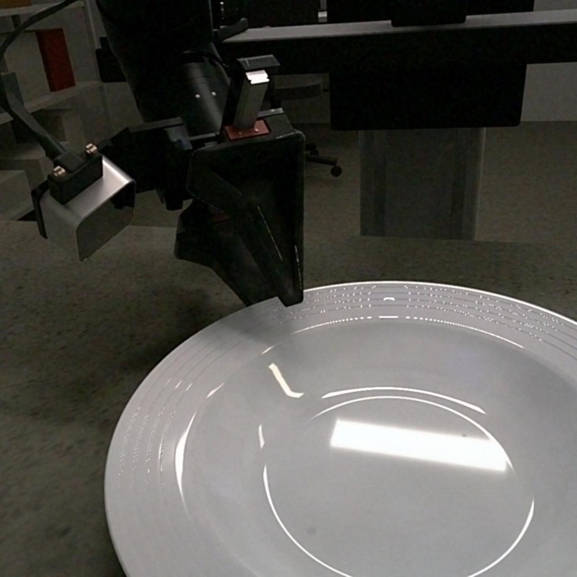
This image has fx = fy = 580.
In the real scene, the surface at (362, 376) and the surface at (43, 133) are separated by 194 mm, point to point.
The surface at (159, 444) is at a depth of 232 mm.
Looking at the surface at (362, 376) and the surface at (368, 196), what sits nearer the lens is the surface at (362, 376).
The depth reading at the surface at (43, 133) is 272 mm.
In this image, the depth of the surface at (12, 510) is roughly 249 mm.
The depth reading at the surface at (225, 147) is 274 mm.
